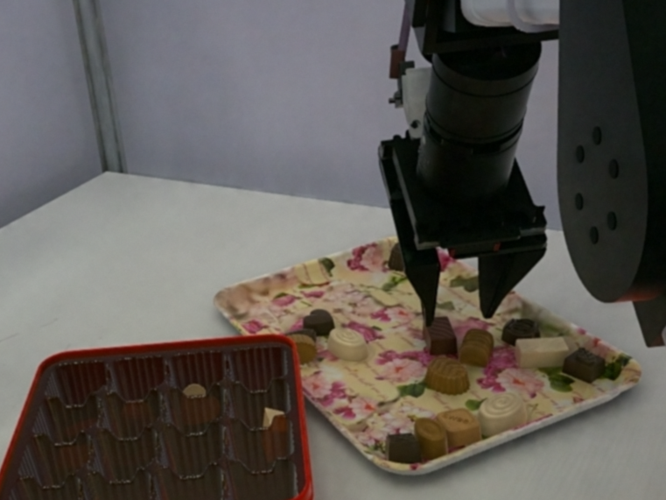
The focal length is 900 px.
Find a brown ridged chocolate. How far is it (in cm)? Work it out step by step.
Position in the image: (441, 369)
Edges: (427, 370), (469, 382)
Span in pixels = √((469 - 427)² + (382 - 370)²) = 44 px
Real span ≈ 3.1 cm
Distance from the camera = focal length · real span / span in pixels = 900 · 3.1 / 44 = 63.4 cm
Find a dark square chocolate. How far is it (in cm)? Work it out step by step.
Position in the image: (577, 360)
Edges: (565, 357), (604, 373)
Span in pixels = √((604 - 565)² + (373 - 357)²) = 42 px
Real span ≈ 2.9 cm
Distance from the camera = focal length · real span / span in pixels = 900 · 2.9 / 42 = 62.1 cm
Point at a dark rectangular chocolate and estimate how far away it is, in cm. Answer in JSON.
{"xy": [436, 338], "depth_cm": 68.1}
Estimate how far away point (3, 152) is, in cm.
105.2
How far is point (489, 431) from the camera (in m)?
0.591
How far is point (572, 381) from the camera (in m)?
0.637
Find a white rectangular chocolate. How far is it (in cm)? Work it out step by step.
Position in the image: (550, 356)
Edges: (514, 354), (568, 351)
Span in pixels = √((568 - 514)² + (354 - 351)²) = 54 px
Real span ≈ 3.8 cm
Distance from the camera = focal length · real span / span in pixels = 900 · 3.8 / 54 = 63.3 cm
